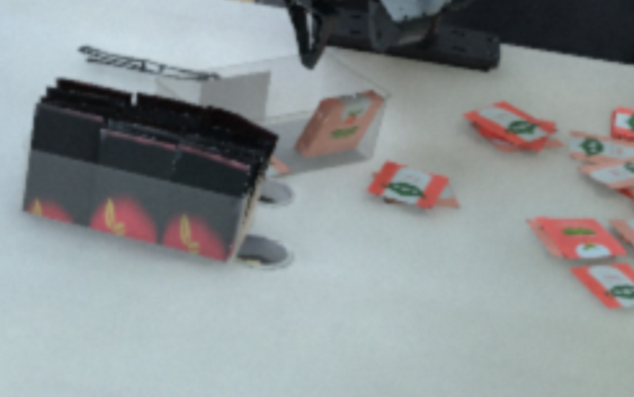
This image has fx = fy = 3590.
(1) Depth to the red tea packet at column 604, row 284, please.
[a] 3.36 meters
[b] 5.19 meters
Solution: a
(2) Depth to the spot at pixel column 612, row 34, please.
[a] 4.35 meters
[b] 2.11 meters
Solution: a
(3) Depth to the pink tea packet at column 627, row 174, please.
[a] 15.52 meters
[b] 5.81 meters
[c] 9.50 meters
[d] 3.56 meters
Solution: d
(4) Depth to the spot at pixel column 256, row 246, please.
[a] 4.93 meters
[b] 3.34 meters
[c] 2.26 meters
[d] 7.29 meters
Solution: b
